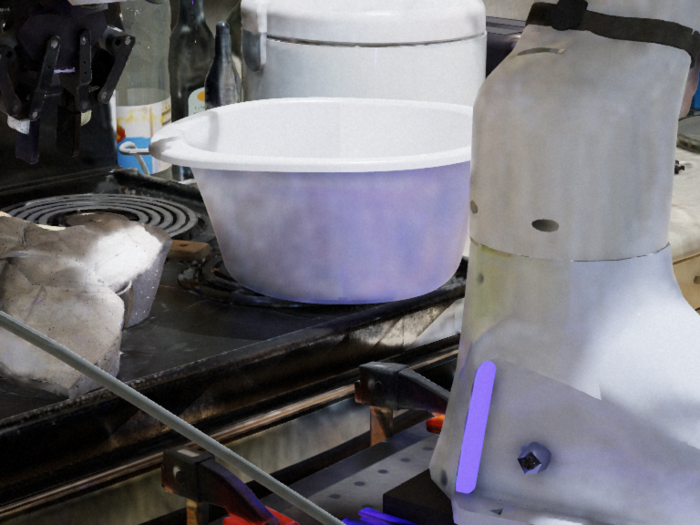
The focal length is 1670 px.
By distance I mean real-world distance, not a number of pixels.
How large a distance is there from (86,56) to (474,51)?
21.70 inches

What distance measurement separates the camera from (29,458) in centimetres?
108.7

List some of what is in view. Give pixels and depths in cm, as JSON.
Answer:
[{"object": "large white bowl", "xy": [276, 168], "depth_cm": 122.8}, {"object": "small dark bottle", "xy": [220, 81], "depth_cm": 174.5}]

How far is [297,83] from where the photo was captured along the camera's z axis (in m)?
1.686

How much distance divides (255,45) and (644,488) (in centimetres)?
94.2

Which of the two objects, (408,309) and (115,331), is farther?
(408,309)

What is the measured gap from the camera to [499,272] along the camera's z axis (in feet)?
2.929

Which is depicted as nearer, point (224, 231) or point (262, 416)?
point (262, 416)

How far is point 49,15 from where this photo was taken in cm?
125.9

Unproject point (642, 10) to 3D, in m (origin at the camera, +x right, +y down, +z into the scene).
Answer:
(0.153, -0.132, 0.874)

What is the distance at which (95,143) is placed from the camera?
1793mm

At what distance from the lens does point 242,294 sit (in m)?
1.365

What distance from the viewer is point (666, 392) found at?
2.816ft

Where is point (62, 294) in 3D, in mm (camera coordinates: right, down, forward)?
(-204, 23, 1186)

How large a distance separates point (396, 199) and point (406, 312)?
11.5 centimetres

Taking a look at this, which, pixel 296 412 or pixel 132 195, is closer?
pixel 296 412

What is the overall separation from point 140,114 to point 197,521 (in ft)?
2.969

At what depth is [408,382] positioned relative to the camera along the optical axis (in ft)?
3.775
